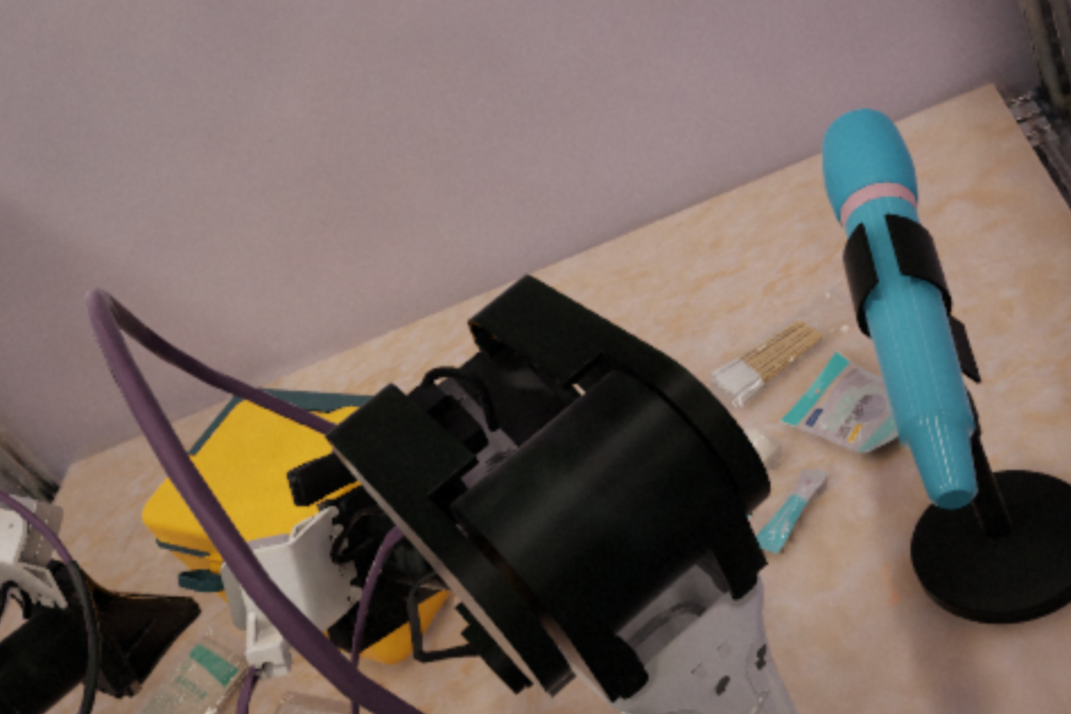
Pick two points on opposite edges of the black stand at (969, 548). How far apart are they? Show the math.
Real span ≈ 10.9 cm
Opposite edges: (926, 596), (1040, 472)
Span in pixels = √((1040 − 926)² + (596 − 472)²) = 168 px
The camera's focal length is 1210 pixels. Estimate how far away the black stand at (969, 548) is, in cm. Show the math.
Depth = focal length × real span / span in pixels = 1210 × 10.9 / 168 = 78.5 cm
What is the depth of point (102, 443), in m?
1.47
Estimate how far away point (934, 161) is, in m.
1.07
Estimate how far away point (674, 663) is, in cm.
37.7
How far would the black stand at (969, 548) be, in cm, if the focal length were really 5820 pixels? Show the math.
Depth = focal length × real span / span in pixels = 5820 × 10.9 / 168 = 377.6 cm
